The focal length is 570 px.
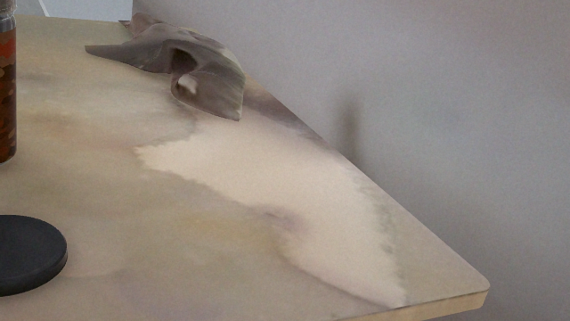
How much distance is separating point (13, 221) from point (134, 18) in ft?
1.761

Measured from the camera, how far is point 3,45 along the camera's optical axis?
1.298ft

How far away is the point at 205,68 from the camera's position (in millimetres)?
673

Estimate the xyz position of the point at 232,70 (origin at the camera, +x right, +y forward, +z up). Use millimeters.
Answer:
(-64, 699, 109)

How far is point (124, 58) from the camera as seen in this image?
0.719 meters

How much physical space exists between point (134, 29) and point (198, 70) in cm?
23.1

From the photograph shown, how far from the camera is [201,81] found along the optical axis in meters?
0.627

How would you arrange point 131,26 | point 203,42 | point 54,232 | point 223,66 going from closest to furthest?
point 54,232 → point 223,66 → point 203,42 → point 131,26

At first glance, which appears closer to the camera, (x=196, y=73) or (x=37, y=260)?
(x=37, y=260)

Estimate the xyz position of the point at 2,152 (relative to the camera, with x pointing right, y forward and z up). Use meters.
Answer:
(-0.210, 0.427, 0.006)

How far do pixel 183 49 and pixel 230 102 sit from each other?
10.9cm

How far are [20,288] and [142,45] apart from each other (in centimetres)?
49.6

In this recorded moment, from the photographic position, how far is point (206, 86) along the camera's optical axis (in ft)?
2.053

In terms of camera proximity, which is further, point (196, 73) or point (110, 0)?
point (110, 0)

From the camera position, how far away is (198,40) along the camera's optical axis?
79.7 cm

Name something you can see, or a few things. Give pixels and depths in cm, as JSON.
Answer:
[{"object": "grey cloth", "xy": [193, 59], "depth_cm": 68.3}]

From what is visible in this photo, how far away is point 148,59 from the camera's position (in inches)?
28.13

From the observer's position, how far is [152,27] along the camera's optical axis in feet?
2.672
